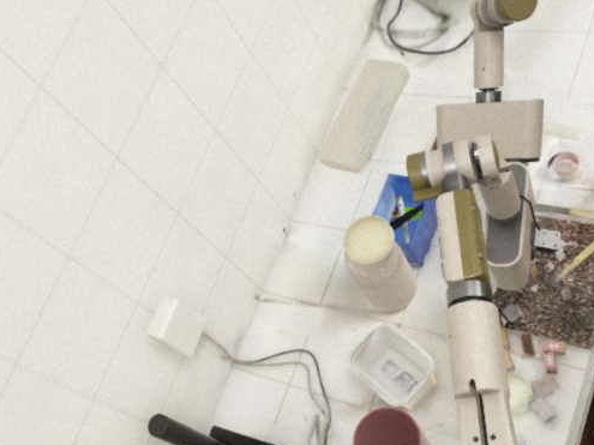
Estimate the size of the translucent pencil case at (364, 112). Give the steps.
Physical size ≈ 25.2 cm
Edge pixels: (336, 169), (391, 61)
Size in pixels = √((391 − 336)² + (169 − 61)²) = 121 px
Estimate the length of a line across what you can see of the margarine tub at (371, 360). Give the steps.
Physical size ≈ 13.7 cm
Edge pixels: (362, 338), (426, 395)
Size in pixels = √((426 − 362)² + (395 − 338)²) = 86 px
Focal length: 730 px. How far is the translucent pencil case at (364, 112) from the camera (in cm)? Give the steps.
Depth = focal length × physical size / size in pixels = 730 × 25.2 / 121 = 152.0 cm
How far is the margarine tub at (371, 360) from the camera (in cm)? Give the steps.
Depth = focal length × physical size / size in pixels = 730 × 13.7 / 86 = 116.3 cm
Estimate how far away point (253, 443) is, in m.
1.255
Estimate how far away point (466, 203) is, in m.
0.799
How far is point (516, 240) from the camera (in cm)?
92.4
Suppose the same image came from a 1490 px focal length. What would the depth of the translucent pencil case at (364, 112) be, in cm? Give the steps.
Depth = focal length × physical size / size in pixels = 1490 × 25.2 / 121 = 310.3 cm
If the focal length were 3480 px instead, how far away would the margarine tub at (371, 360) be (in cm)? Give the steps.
Depth = focal length × physical size / size in pixels = 3480 × 13.7 / 86 = 554.4 cm
